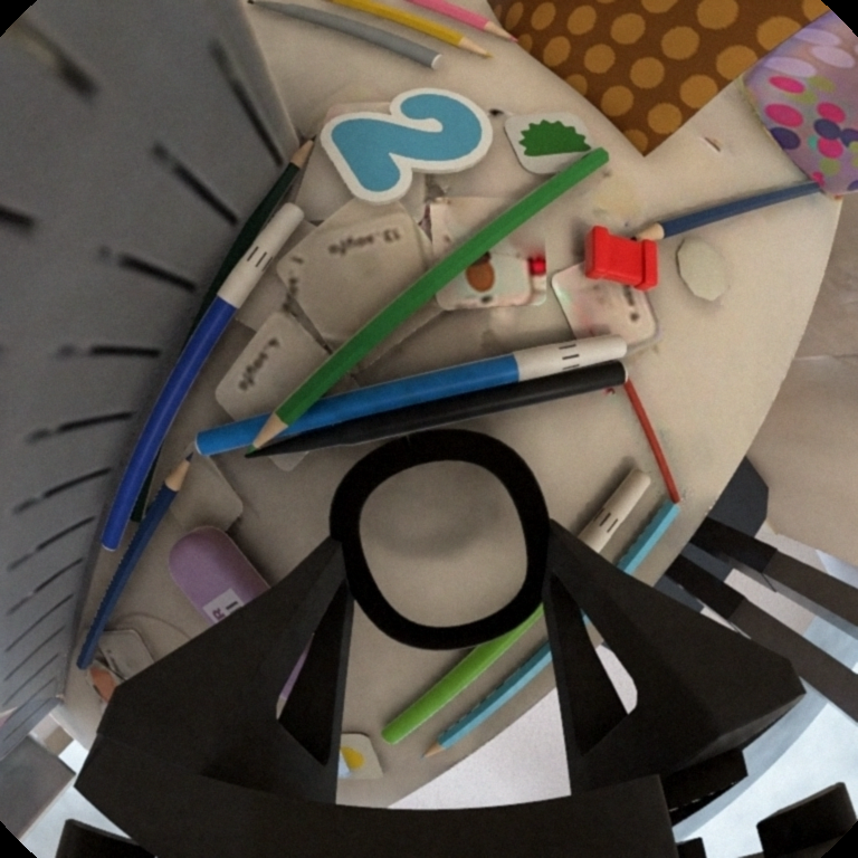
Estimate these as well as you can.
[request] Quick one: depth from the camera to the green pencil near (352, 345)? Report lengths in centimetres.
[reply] approximately 11.7 cm
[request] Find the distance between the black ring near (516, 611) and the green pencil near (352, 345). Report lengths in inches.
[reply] approximately 3.6 in
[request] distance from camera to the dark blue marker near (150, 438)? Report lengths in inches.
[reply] approximately 4.8 in
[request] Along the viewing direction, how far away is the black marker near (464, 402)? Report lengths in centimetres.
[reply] approximately 12.4 cm
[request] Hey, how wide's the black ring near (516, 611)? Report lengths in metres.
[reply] approximately 0.053 m
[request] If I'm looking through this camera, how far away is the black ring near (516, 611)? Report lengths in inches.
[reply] approximately 4.1 in
